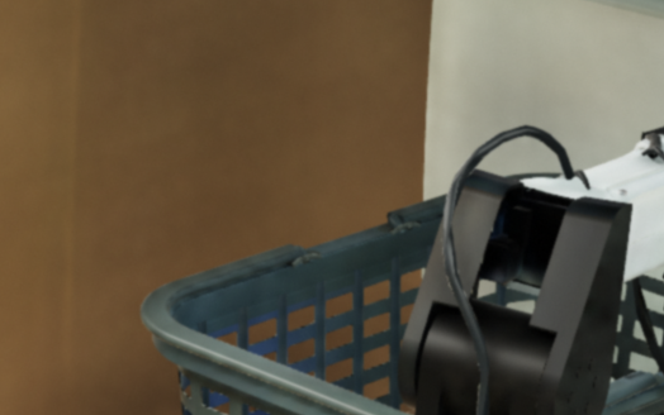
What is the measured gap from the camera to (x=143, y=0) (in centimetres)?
243.8

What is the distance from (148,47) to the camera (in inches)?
96.67

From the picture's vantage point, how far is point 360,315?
2.375 m

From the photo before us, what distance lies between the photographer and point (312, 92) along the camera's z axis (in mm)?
2621

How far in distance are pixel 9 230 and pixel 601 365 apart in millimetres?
659

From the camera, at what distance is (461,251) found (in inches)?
72.07

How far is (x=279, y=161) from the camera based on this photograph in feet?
8.556

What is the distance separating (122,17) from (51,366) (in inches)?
9.45

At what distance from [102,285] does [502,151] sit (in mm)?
379

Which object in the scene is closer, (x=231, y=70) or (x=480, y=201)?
(x=480, y=201)

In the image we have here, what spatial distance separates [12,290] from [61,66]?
0.151 meters

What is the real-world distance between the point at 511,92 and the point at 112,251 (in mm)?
372

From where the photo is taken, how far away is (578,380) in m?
1.808

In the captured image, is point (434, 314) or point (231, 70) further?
point (231, 70)

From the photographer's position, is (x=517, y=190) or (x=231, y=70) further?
(x=231, y=70)

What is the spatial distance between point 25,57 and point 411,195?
18.94 inches

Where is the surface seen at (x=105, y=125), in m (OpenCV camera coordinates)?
(-0.151, -0.055, 2.440)

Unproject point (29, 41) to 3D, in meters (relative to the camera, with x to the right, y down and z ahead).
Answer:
(-0.195, -0.107, 2.354)

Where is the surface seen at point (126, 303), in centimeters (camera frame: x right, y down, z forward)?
(-14.1, 6.6, 250.1)

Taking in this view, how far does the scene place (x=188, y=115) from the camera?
251.0cm

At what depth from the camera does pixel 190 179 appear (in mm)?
2529
